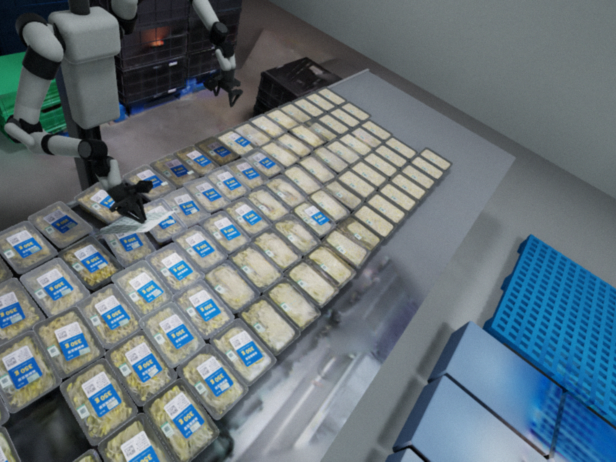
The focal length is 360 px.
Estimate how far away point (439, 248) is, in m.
1.645
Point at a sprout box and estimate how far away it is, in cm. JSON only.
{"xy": [279, 250], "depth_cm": 136.7}
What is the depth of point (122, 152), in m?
2.728
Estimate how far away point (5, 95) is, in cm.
215.3
